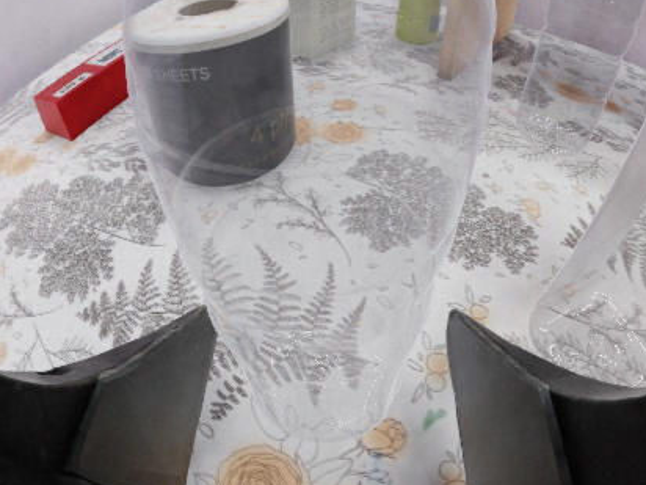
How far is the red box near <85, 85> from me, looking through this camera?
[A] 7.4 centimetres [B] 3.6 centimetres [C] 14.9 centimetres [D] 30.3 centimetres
D
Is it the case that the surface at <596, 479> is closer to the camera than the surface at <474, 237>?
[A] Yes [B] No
A
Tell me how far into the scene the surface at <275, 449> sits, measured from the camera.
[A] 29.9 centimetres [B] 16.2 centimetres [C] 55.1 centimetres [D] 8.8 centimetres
B
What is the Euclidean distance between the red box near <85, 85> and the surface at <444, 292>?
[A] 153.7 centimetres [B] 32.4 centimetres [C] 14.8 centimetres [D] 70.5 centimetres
B
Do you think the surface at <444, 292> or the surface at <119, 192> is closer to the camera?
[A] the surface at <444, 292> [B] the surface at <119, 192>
A
